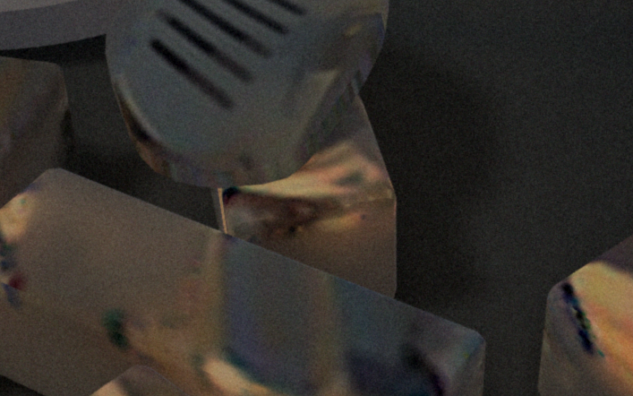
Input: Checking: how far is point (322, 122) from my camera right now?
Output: 297 mm
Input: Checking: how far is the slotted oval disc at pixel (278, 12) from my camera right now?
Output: 325 mm
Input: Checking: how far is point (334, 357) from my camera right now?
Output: 258 mm
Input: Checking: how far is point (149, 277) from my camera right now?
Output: 275 mm
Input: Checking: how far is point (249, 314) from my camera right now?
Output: 266 mm
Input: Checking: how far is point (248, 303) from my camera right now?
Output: 268 mm
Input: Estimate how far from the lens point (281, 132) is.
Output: 298 mm
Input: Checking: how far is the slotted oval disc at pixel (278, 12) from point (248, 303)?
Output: 78 mm
